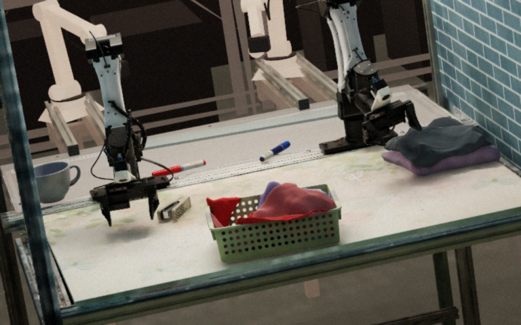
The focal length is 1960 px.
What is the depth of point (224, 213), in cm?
446.8
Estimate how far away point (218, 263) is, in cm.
432.7
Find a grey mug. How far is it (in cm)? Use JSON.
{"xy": [55, 183], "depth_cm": 494.8}
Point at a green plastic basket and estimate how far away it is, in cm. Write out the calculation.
Position in the image: (216, 233)
Endpoints: (211, 233), (341, 211)
Apparent size = sqrt((341 - 211)^2 + (233 - 211)^2) = 132 px
True size: about 28.9 cm
Depth = focal length * true size / apparent size = 1960 * 28.9 / 132 = 429.1 cm
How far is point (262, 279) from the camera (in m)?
4.230
